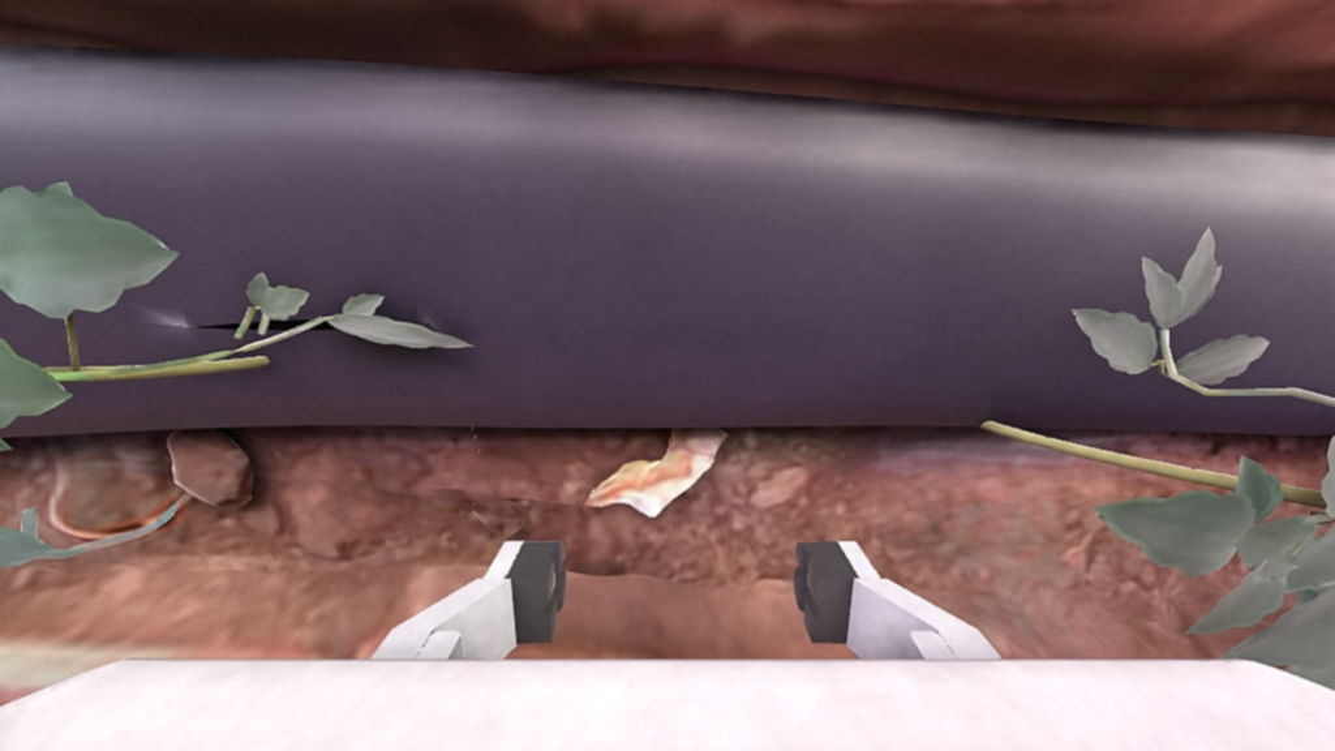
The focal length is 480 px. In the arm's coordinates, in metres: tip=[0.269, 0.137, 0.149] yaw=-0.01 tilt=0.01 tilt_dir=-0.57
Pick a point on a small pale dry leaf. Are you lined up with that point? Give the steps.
Small pale dry leaf: at (675, 468)
Spot straight below the gripper: (673, 452)
Offset right in the image ≈ 0.001 m
Offset up in the image ≈ -0.005 m
Image right, in the arm's axes = (cos(yaw), sin(yaw)) = (cos(-0.01), sin(-0.01)) = (1.000, -0.010)
Image up, in the arm's axes = (-sin(yaw), cos(yaw)) = (0.010, 1.000)
Move = offset right * image right + offset up * image up = 0.001 * (1.000, -0.010) + (-0.005) * (0.010, 1.000) = (0.001, -0.005) m
Goal = tip + move = (0.269, 0.137) + (0.001, -0.005) = (0.270, 0.132) m
Length of the move = sqrt(0.001^2 + (-0.005)^2) = 0.005 m
Lined up (within 0.02 m)? 0.005 < 0.02, so yes
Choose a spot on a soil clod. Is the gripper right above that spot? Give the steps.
Soil clod: at (213, 466)
Spot straight below the gripper: (673, 452)
Offset right in the image ≈ -0.186 m
Offset up in the image ≈ -0.003 m
Image right, in the arm's axes = (cos(yaw), sin(yaw)) = (cos(-0.01), sin(-0.01)) = (1.000, -0.010)
Image up, in the arm's axes = (-sin(yaw), cos(yaw)) = (0.010, 1.000)
Move = offset right * image right + offset up * image up = -0.186 * (1.000, -0.010) + (-0.003) * (0.010, 1.000) = (-0.186, -0.001) m
Goal = tip + move = (0.269, 0.137) + (-0.186, -0.001) = (0.083, 0.136) m
Length of the move = sqrt((-0.186)^2 + (-0.001)^2) = 0.186 m
Lined up (within 0.02 m)? 0.186 >= 0.02, so no
